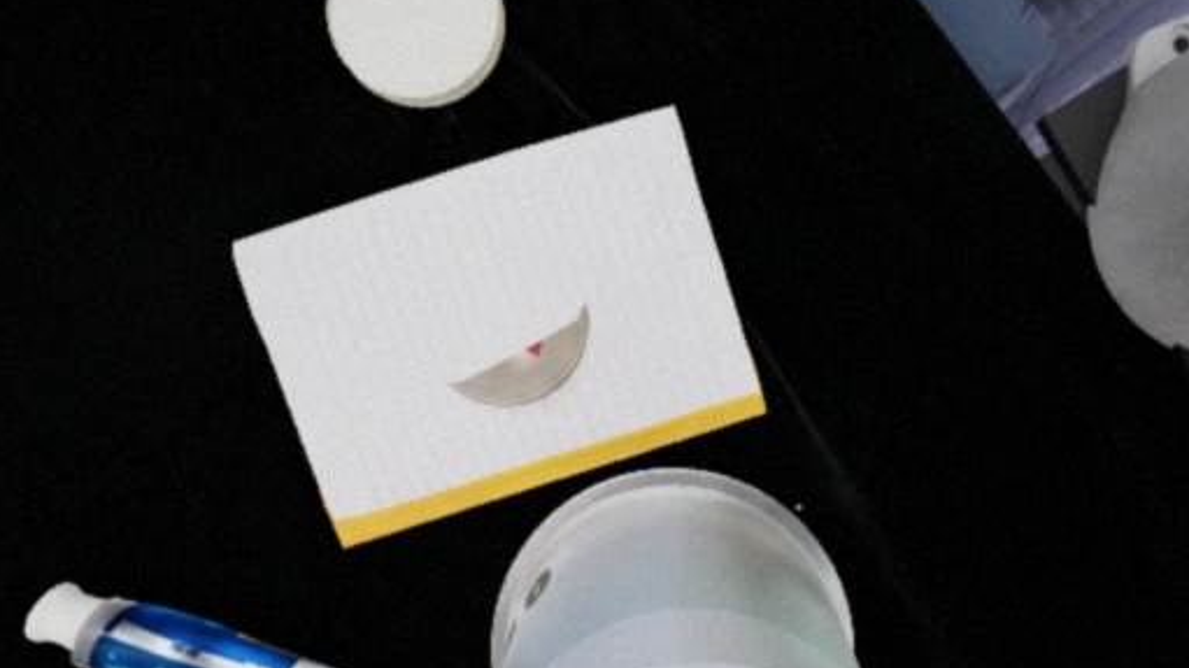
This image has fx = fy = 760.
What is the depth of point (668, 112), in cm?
34.4
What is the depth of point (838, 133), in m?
0.358
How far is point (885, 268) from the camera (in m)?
0.360
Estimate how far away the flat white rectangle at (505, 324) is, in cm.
34.5
